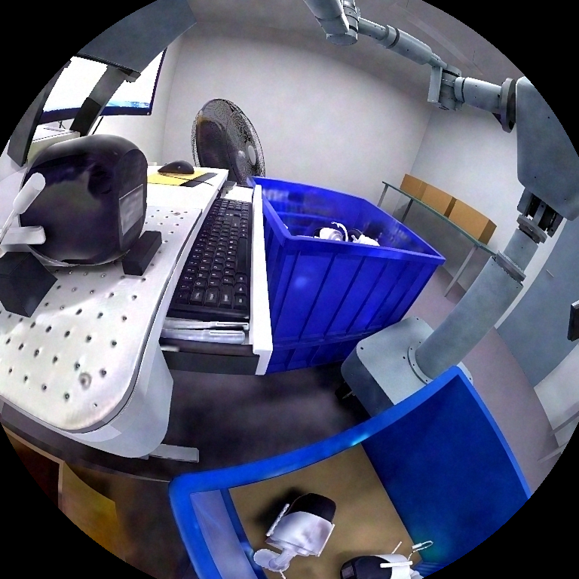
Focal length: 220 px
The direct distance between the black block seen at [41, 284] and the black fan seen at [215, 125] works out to 103.1 cm.
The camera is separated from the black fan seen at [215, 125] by 79.0 cm.
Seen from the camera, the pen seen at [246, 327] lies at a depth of 25.8 cm.
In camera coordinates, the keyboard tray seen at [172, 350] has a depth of 18.2 cm.
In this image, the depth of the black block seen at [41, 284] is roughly 11.1 cm.
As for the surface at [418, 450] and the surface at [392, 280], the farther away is the surface at [392, 280].
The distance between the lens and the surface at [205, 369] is 20.8 cm.
